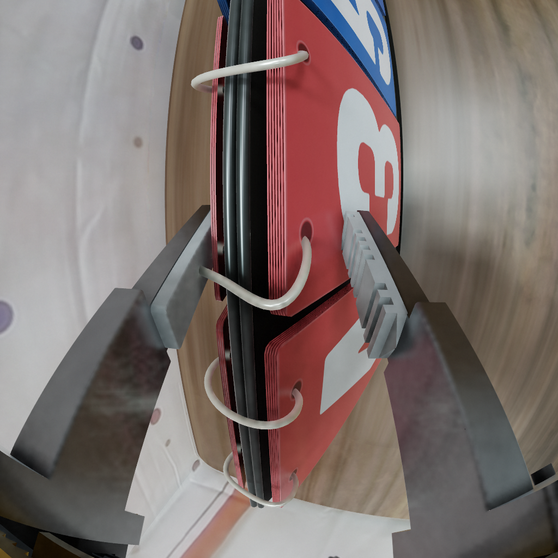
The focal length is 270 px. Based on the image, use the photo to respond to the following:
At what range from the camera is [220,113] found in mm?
60

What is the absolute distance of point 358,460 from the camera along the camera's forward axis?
0.24m

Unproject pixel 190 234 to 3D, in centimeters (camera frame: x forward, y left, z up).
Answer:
(6.2, 2.1, 1.1)

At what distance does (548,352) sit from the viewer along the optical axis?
0.15 metres

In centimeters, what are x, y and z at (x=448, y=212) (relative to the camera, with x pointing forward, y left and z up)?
(16.2, -11.8, 4.7)

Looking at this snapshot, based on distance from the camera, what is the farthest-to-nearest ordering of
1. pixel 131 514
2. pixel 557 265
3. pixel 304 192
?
pixel 557 265, pixel 304 192, pixel 131 514

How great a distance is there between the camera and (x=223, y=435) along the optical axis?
305 millimetres

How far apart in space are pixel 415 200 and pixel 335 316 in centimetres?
13.1

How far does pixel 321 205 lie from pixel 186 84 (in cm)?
24.1

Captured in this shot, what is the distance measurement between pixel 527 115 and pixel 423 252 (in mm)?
143

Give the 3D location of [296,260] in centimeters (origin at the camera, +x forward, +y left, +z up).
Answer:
(5.9, -0.4, 0.4)

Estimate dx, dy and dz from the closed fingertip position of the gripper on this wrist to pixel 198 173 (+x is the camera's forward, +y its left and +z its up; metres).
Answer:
(0.145, 0.073, 0.079)

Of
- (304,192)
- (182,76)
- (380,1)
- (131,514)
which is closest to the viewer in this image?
(131,514)

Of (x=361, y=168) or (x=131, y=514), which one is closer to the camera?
(x=131, y=514)

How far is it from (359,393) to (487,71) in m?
0.25

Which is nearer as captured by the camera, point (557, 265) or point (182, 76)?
point (557, 265)

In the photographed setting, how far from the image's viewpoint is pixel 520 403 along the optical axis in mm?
164

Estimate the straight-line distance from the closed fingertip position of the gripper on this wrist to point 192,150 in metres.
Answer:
0.19

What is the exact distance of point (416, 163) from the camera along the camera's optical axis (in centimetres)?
16.2

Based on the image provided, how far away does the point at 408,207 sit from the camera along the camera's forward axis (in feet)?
0.56

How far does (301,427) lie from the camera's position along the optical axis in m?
0.08

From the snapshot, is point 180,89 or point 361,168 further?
point 180,89

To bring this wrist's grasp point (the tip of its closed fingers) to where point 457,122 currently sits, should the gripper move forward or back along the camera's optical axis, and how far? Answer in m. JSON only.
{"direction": "forward", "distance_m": 0.062}

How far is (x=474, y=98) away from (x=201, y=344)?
0.33 m

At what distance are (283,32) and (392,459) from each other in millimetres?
326

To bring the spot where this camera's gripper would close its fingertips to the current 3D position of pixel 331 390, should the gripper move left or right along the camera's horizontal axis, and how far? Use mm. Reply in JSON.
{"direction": "right", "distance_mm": 19}

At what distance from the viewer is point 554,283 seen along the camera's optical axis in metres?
0.14
